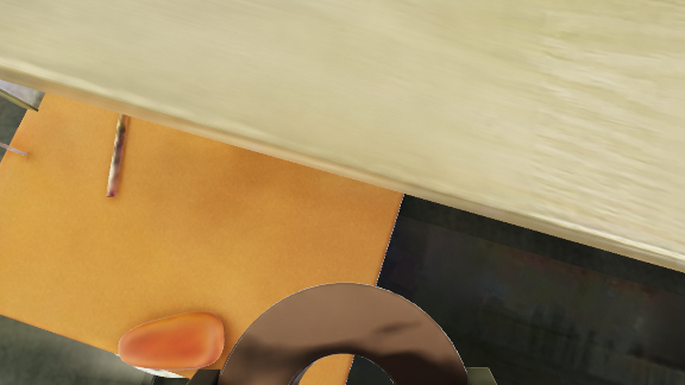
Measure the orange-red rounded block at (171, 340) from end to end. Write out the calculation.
Physical size: about 8.8 cm
Opposite edges: (120, 340), (223, 340)
Size in pixels = 223 - 120 = 103 px
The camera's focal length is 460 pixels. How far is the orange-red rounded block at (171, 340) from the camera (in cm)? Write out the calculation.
Depth = focal length * physical size / size in pixels = 460 * 8.8 / 103 = 39.3 cm
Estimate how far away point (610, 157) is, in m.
0.23
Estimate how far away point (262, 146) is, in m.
0.24
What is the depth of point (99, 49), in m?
0.24
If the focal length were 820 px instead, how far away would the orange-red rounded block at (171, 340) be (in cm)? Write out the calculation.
Depth = focal length * physical size / size in pixels = 820 * 8.8 / 103 = 70.1 cm
